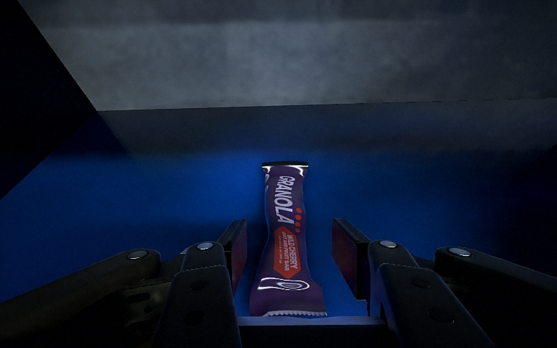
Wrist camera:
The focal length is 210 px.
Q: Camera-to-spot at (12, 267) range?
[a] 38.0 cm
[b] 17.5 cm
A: [b] 17.5 cm
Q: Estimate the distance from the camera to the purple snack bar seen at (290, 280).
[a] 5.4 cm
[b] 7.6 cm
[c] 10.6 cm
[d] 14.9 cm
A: [d] 14.9 cm
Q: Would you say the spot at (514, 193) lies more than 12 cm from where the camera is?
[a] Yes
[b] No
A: [a] Yes
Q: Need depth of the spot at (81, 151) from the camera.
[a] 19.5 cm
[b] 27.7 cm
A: [b] 27.7 cm
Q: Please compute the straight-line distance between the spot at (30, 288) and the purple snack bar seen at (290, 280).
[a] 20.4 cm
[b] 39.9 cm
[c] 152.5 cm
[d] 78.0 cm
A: [a] 20.4 cm
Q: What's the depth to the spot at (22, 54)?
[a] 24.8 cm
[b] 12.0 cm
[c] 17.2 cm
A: [a] 24.8 cm
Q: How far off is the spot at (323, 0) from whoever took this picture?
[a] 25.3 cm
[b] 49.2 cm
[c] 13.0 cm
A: [a] 25.3 cm
